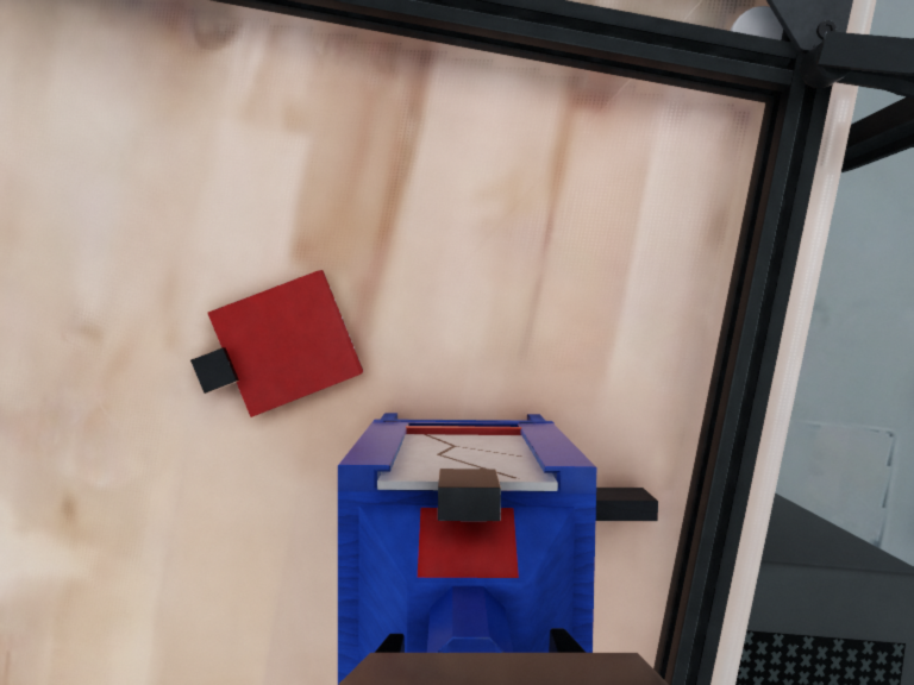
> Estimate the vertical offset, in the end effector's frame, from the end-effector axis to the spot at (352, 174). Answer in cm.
Shift 15.3 centimetres up.
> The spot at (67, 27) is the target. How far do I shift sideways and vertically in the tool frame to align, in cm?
It's 19.9 centimetres left and 22.4 centimetres up.
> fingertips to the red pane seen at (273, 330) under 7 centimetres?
no
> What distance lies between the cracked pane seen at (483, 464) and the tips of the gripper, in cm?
About 5.5 centimetres.
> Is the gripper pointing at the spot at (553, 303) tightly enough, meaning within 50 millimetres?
no
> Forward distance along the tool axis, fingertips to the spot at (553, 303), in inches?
Still 5.1 inches.
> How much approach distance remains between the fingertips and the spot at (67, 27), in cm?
14.4 centimetres in the pointing direction.
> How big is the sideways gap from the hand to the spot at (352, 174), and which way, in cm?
Looks like 5.8 centimetres left.
